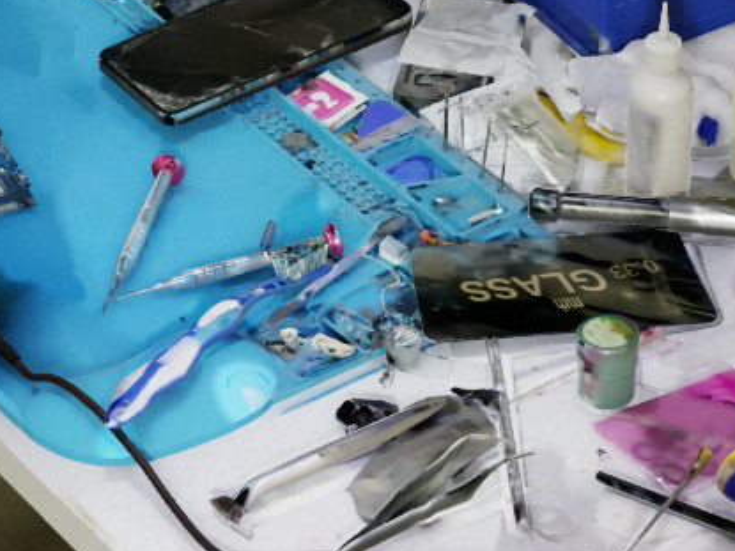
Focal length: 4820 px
If I'm looking through this camera, how far away is the black glass card at pixel (548, 271)?
a: 73 centimeters b: 245 centimeters c: 134 centimeters d: 450 centimeters
b

what's the real distance the black glass card at pixel (548, 271) to the surface at (339, 48)
a: 38 centimeters b: 21 centimeters c: 12 centimeters d: 67 centimeters
b

Please tell me the depth of the surface at (298, 22) as seen from the camera.
a: 261 centimeters b: 142 centimeters
a

Say the depth of the surface at (595, 147).
a: 491 centimeters b: 254 centimeters
b

